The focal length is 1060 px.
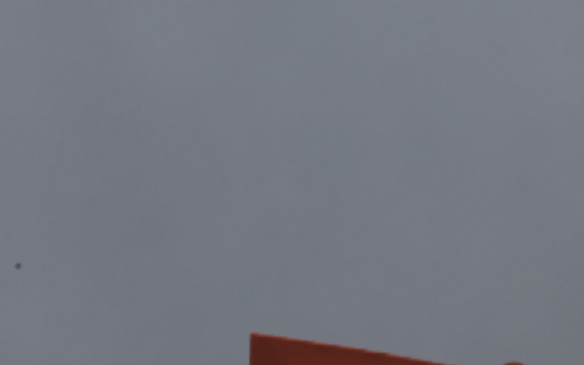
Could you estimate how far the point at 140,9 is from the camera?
550 mm

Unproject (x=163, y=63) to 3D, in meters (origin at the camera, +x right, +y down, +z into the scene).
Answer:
(-0.066, -0.062, 0.557)

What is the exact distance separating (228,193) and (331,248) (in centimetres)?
6.9

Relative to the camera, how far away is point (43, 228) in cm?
54.9

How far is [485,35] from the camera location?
0.61 meters

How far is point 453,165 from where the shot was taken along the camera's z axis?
0.62 m

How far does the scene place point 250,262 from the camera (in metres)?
0.59

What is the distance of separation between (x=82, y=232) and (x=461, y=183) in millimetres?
218

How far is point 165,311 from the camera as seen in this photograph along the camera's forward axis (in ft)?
1.89

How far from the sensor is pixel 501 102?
2.048ft

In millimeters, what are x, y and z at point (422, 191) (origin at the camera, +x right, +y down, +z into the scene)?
(76, 5, 615)

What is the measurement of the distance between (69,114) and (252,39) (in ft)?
0.34

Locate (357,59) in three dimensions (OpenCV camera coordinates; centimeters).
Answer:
(3.7, -6.9, 59.1)

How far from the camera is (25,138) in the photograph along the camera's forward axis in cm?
54.1

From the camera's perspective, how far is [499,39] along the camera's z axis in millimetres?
619
